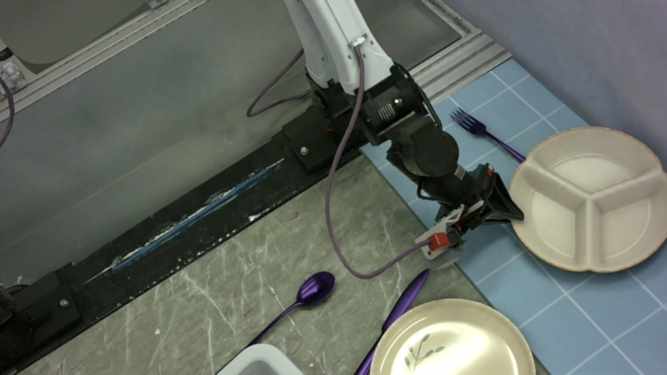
Q: Tell me which of the beige divided plate at <623, 192> and the spot at pixel <229, 210> sits nearer to the lens.
(A) the beige divided plate at <623, 192>
(B) the spot at pixel <229, 210>
A: (A)
Q: Tell me which of the spot at pixel <58, 180> and the purple spoon at <315, 290> sits nearer to the lens.
(A) the purple spoon at <315, 290>
(B) the spot at pixel <58, 180>
A: (A)
Q: Tell me which of the spot at pixel <467, 285> and the spot at pixel <17, 230> sits nearer to the lens.
(A) the spot at pixel <17, 230>
(B) the spot at pixel <467, 285>
A: (B)
Q: Tell me which of the spot at pixel <119, 123> and the purple utensil at <479, 126> sits nearer to the lens.
(A) the purple utensil at <479, 126>
(B) the spot at pixel <119, 123>
A: (A)
Q: Tell me which of the spot at pixel <482, 50> and the spot at pixel <298, 304> sits nearer to the lens.
(A) the spot at pixel <482, 50>
(B) the spot at pixel <298, 304>
A: (B)
